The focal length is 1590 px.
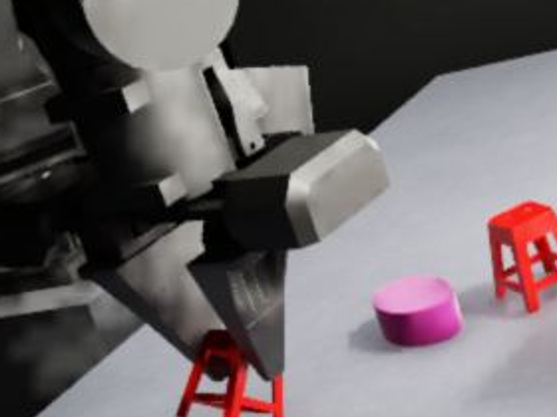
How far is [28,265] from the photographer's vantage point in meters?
0.709

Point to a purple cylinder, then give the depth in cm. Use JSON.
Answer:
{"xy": [434, 306], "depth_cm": 72.9}

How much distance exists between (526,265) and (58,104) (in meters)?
0.228

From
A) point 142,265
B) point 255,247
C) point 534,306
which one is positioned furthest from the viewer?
point 534,306

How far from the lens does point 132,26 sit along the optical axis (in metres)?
0.556

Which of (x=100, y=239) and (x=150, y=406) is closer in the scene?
(x=100, y=239)

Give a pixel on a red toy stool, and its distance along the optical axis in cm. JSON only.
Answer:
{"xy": [217, 342], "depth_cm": 69.1}

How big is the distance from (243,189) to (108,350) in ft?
1.356

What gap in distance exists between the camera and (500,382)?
0.670m

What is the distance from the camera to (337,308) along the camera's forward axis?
2.716ft

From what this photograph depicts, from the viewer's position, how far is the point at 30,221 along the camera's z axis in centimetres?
69.8

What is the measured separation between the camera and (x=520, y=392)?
0.654m

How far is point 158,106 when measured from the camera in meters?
0.640

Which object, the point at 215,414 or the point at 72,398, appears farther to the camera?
the point at 72,398

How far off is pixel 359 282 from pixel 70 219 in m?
0.196

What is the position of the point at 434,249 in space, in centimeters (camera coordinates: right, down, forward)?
(8.6, 2.2, 86.9)

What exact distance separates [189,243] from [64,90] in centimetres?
9.8

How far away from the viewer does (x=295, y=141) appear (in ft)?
2.112

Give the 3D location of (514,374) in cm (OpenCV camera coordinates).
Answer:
(10.0, 7.1, 67.3)
